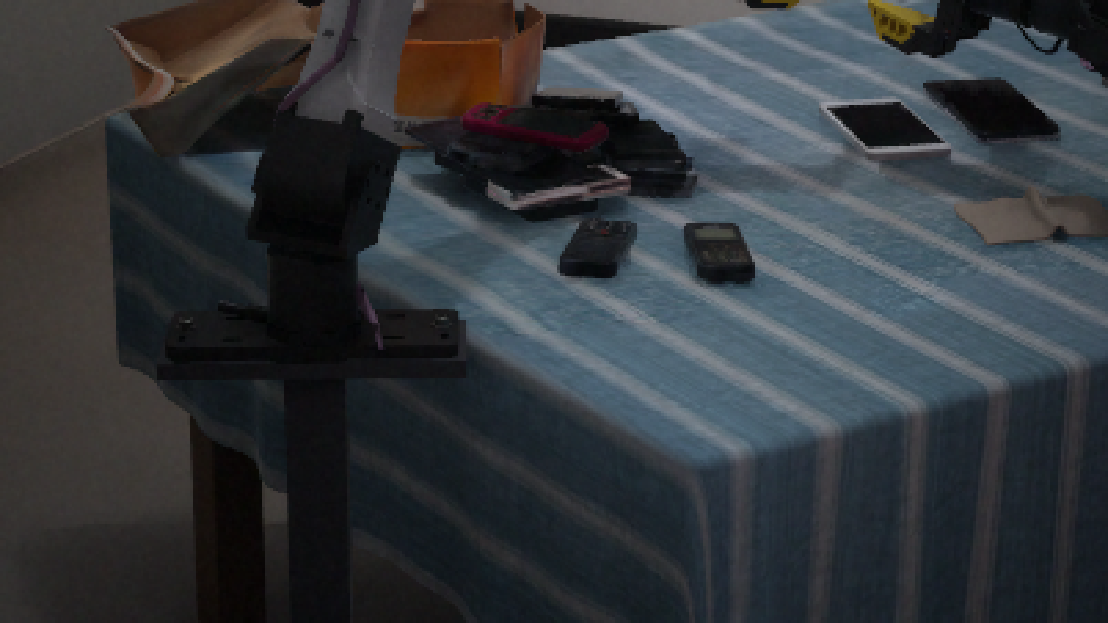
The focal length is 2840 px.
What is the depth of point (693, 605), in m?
1.84
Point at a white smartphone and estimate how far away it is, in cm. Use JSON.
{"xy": [891, 117], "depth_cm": 250.6}
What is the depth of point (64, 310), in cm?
336.7
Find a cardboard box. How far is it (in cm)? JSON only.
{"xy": [188, 73], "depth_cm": 248.8}
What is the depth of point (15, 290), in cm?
342.8
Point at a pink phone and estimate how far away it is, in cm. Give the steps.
Location: (585, 136)
Edge pixels: (463, 113), (605, 140)
Apparent size = sqrt((605 - 463)^2 + (140 - 113)^2) = 145 px
Actual size: about 11.8 cm
Depth = focal length * actual size / apparent size = 2840 * 11.8 / 145 = 231.1 cm
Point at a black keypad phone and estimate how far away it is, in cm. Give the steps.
Location: (734, 263)
Edge pixels: (689, 256), (749, 248)
Apparent size = sqrt((749 - 689)^2 + (256 - 248)^2) = 61 px
Actual size: about 4.8 cm
Depth = focal length * actual size / apparent size = 2840 * 4.8 / 61 = 223.5 cm
